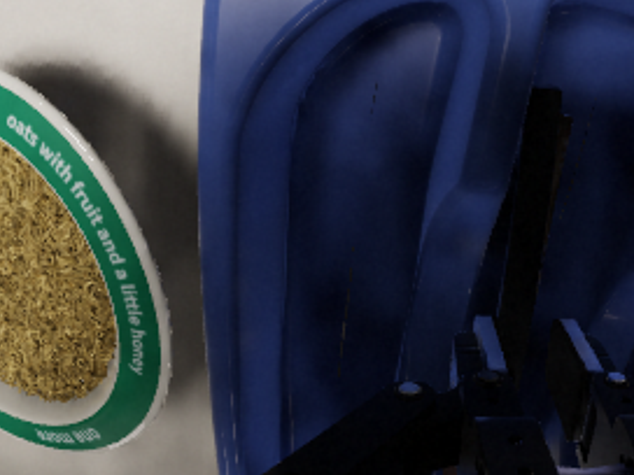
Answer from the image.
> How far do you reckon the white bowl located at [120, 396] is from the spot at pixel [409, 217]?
Approximately 121mm.
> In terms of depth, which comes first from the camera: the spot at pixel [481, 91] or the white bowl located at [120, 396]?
The spot at pixel [481, 91].
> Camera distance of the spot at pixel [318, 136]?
Approximately 174mm.
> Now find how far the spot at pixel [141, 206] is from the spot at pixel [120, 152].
Approximately 22mm.
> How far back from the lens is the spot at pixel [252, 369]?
Approximately 181mm.
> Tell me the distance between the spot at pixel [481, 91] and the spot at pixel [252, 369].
Approximately 117mm.
